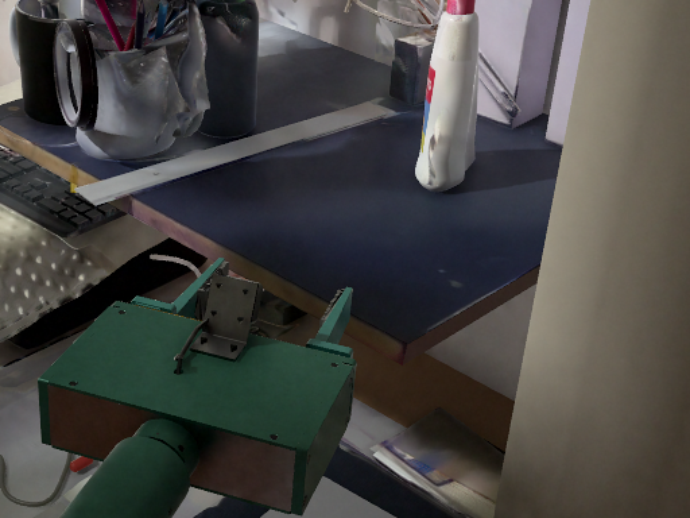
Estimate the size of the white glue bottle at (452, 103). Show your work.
Real span ~ 15.1 cm
Edge pixels: (441, 191), (465, 14)
Span in the image = sqrt((465 - 441)**2 + (191 - 14)**2) = 179 px
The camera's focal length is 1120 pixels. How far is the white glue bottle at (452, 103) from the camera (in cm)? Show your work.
Distance = focal length * real span / span in the image = 1120 * 15.1 / 179 = 94.5 cm
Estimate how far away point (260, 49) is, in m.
1.248
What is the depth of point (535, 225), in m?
0.943
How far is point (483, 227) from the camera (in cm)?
93.5
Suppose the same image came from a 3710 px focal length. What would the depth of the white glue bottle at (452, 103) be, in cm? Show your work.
Distance = focal length * real span / span in the image = 3710 * 15.1 / 179 = 313.0 cm
